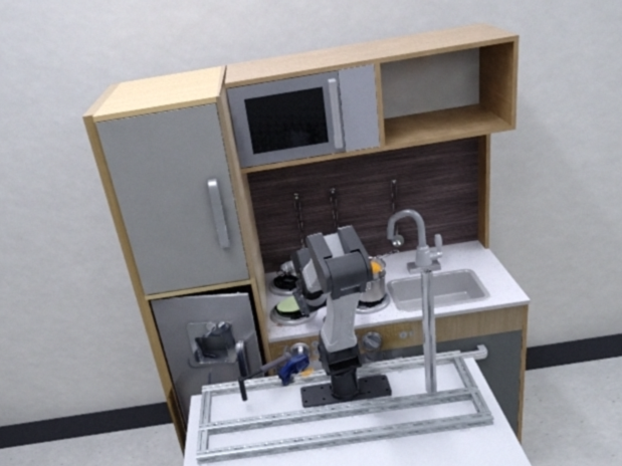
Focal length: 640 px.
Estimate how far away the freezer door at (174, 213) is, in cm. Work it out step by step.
Real size ≈ 42.4 cm
Opposite edges: (155, 112), (189, 288)
Apparent size = √((189 - 155)² + (288 - 112)²) = 179 px
Distance = focal length × real size / apparent size = 640 × 42.4 / 179 = 151.6 cm
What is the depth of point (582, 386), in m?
2.190
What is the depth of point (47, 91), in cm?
176.1
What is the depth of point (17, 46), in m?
1.701
